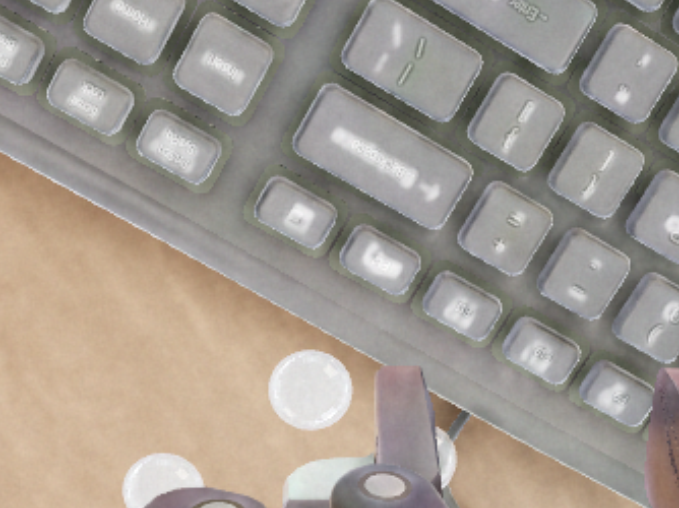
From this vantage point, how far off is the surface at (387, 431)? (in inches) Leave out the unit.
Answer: 5.5
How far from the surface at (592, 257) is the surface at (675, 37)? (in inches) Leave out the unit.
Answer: 1.8
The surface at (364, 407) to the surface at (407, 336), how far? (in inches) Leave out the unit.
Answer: 1.4
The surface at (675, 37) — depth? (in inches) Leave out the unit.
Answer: 8.5
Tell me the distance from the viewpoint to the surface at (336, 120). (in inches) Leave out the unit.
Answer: 8.4
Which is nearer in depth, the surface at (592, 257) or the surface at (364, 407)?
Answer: surface at (592, 257)
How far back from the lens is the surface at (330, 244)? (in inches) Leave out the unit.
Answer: 8.7
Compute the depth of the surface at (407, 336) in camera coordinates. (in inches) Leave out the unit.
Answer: 8.9
